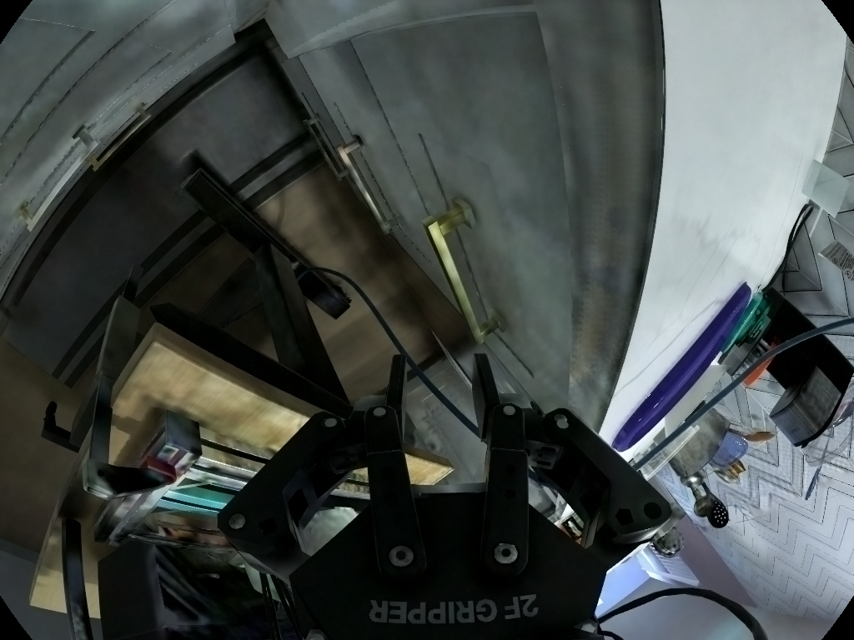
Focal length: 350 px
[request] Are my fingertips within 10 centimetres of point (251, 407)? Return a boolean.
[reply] false
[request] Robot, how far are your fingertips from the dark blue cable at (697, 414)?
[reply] 33.0 centimetres
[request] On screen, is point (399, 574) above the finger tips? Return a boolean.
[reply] false
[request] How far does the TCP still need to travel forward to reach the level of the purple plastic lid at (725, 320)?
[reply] 1.6 centimetres
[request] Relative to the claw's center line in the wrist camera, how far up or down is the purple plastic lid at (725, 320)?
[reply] up by 1.9 centimetres
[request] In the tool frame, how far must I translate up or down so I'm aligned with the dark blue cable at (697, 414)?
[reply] down by 13.1 centimetres
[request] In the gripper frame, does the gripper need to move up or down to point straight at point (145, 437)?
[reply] down
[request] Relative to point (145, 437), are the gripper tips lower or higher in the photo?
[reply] higher
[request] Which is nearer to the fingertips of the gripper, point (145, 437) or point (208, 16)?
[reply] point (145, 437)
